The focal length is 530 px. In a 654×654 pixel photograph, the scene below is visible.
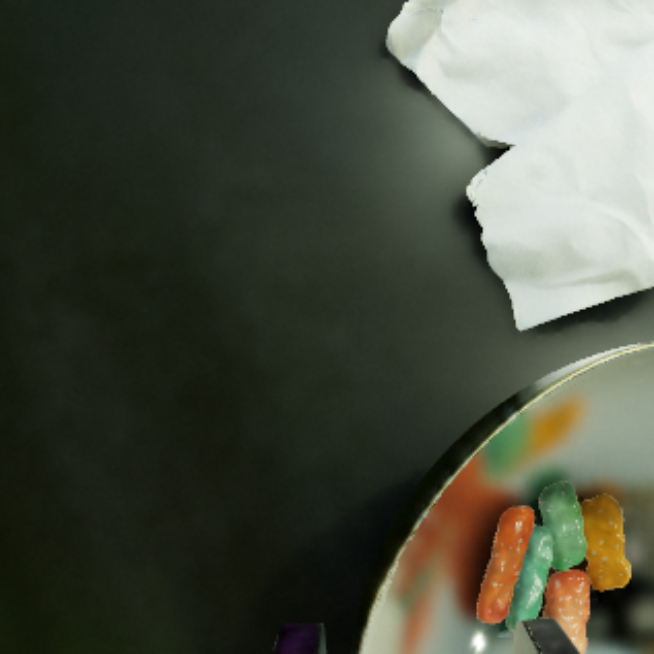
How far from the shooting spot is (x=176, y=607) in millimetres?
128

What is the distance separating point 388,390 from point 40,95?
13.8 cm

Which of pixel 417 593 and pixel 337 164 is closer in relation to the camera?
pixel 417 593

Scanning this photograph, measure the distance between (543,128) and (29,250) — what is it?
14.8cm

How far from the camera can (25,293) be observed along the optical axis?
133mm

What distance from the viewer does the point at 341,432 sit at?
0.440 ft

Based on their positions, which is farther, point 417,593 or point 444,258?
point 444,258

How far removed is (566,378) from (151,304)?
4.05 inches

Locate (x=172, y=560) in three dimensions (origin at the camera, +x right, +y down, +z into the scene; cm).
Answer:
(-4.3, 6.2, 13.0)

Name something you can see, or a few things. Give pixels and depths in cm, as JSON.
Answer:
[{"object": "green gummy sweet", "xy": [537, 551], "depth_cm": 12.4}, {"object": "orange gummy sweet", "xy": [502, 562], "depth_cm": 12.4}, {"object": "yellow-orange gummy sweet", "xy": [607, 531], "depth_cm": 12.4}]

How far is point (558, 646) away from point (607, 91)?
14.3 cm

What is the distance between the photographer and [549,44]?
13.5cm

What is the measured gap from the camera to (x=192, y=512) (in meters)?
0.131

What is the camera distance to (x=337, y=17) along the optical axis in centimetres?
14.3

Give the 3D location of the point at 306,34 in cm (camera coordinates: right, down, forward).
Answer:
(-0.8, -8.8, 14.2)

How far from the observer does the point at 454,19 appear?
13.9 centimetres

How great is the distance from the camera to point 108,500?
13.0 cm
